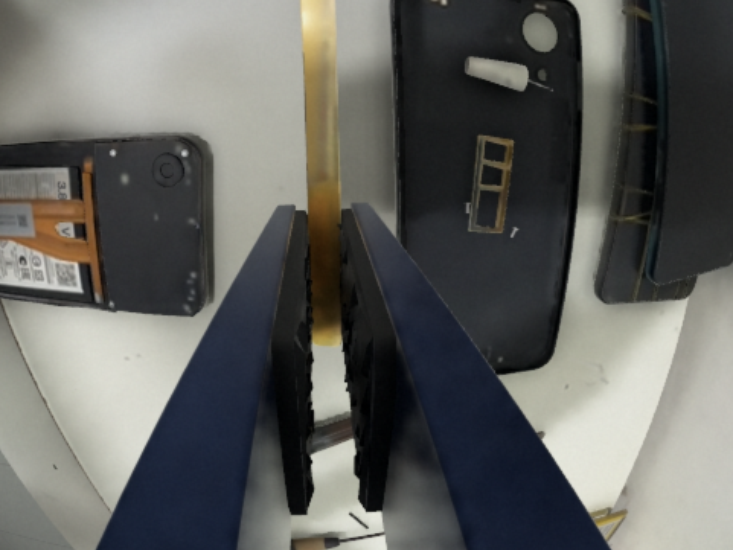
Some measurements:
Question: Camera distance of the white tapered cylinder at x=496, y=73 in millimeters?
Answer: 137 millimetres

Question: Need depth of the dark phone at x=698, y=185 from the camera. (Unit: millimeters)
Answer: 154 millimetres

Question: Checking: how far is pixel x=104, y=154 from my camera right now in millimeters?
Answer: 133 millimetres

